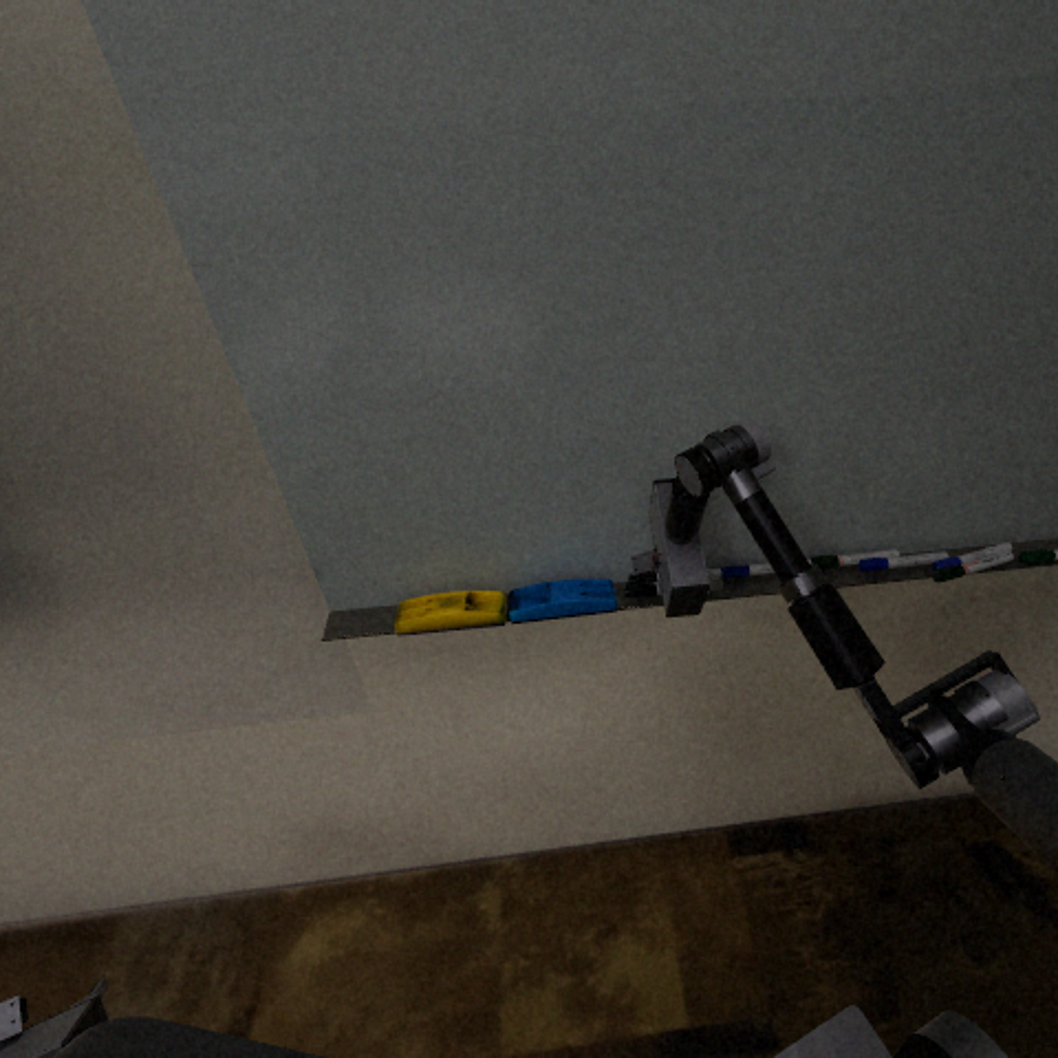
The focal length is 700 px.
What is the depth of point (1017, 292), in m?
0.829
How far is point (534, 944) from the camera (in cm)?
141.4
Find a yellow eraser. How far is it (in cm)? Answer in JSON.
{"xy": [415, 622], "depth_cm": 95.3}
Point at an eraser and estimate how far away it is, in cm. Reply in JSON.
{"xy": [556, 596], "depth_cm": 97.7}
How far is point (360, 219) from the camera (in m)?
0.687
